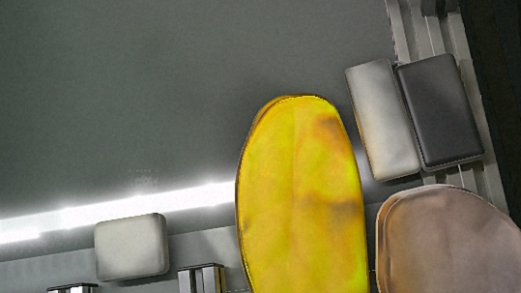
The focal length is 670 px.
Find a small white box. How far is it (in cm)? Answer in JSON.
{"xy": [127, 242], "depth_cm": 53.1}
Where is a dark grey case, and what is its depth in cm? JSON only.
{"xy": [429, 87], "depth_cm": 53.2}
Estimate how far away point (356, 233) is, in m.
0.50
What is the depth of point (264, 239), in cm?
50.9
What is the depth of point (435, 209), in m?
0.49
